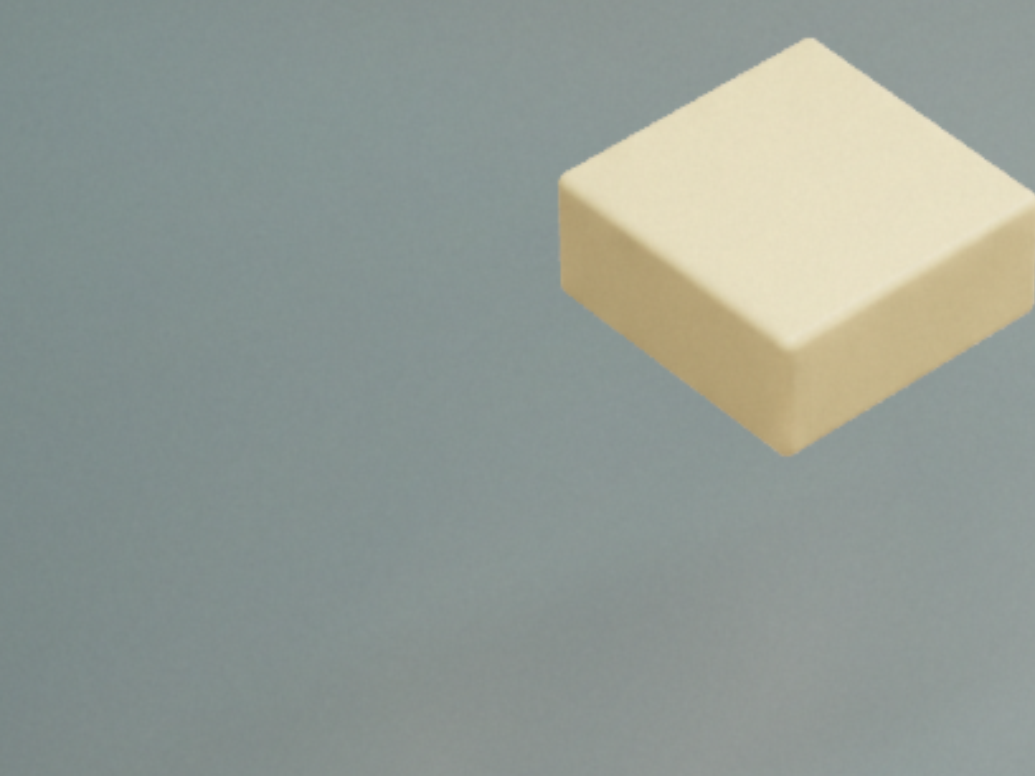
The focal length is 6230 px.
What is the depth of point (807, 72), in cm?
53.2
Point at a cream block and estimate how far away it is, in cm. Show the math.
Pixel: (863, 262)
Edge pixels: (632, 342), (961, 143)
Apparent span = sqrt((961 - 632)**2 + (342 - 143)**2) = 385 px
Real span ~ 3.2 cm
Depth = focal length * real span / apparent span = 6230 * 3.2 / 385 = 51.8 cm
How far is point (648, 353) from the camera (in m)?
0.52
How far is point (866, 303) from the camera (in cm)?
51.2
